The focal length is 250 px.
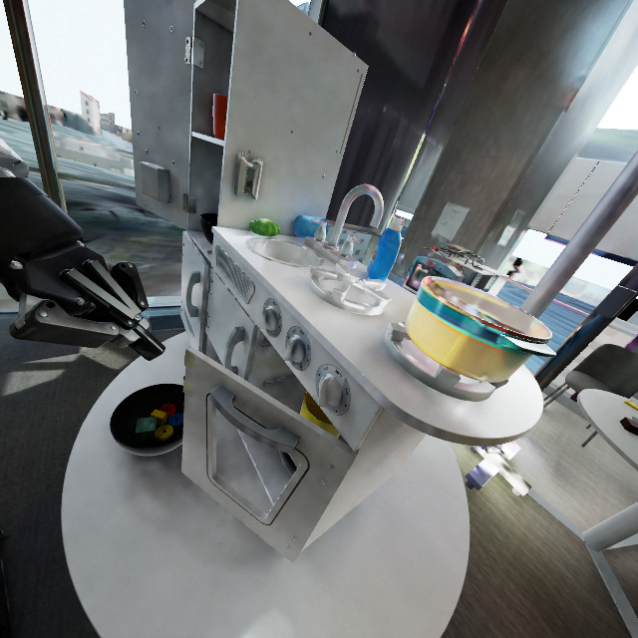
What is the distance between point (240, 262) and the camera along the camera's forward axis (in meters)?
0.448

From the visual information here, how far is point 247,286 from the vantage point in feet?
1.422

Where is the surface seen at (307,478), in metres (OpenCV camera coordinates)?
(-0.014, 0.199, 0.316)

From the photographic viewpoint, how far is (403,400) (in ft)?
0.751

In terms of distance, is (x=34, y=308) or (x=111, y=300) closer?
(x=34, y=308)

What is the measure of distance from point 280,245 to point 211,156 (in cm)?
33.9

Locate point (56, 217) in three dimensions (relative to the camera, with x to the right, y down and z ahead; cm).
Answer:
(-21.0, -8.1, 20.2)

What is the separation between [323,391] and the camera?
27.7 cm

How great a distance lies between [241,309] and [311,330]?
214mm

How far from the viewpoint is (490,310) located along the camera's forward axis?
30.6 centimetres

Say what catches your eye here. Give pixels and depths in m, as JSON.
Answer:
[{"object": "green block", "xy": [143, 429], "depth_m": 0.548}, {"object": "sink basin", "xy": [275, 252], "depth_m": 0.583}, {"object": "yellow pot", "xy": [495, 341], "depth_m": 0.211}, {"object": "white toy kitchen", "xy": [276, 337], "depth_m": 0.375}, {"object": "blue bottle", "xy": [392, 239], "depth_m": 0.478}]

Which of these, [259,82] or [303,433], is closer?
[303,433]

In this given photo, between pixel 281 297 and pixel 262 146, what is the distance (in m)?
0.360

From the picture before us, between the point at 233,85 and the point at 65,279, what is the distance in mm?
431

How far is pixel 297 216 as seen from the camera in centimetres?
61.7

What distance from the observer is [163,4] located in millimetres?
555

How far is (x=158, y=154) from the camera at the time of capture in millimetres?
704

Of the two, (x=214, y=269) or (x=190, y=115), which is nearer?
(x=214, y=269)
